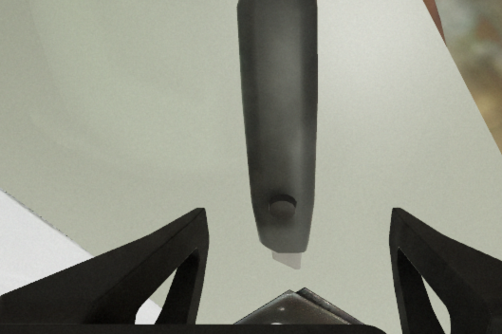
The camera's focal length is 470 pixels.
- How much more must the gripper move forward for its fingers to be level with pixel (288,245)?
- around 4.0 cm
